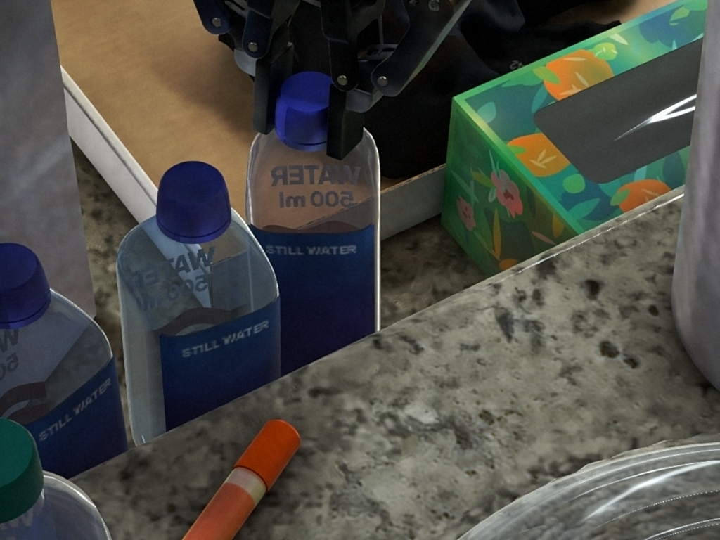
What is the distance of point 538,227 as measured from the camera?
1.056m

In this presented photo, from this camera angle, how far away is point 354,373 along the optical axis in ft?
3.082

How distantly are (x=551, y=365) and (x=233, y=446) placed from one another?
13.8 centimetres

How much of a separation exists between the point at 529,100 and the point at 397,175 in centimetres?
11.3

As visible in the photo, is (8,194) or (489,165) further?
(489,165)

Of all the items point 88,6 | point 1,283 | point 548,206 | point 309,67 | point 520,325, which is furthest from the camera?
point 88,6

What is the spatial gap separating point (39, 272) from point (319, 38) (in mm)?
339

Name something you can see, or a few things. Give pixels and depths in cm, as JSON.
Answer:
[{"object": "orange marker", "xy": [223, 503], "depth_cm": 87.6}]

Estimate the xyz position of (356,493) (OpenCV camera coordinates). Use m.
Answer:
(-0.002, 0.089, 0.897)

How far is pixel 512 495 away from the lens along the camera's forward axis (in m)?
0.895

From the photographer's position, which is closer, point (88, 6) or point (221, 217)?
point (221, 217)

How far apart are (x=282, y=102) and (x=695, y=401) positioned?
21.5 centimetres

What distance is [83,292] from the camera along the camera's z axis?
3.598 feet

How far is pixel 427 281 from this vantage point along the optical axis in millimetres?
1130

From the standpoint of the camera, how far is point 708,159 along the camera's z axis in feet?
2.842

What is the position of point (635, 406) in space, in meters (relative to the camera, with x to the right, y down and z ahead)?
(0.113, 0.056, 0.925)

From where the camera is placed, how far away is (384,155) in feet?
3.836

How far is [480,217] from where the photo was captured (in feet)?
3.640
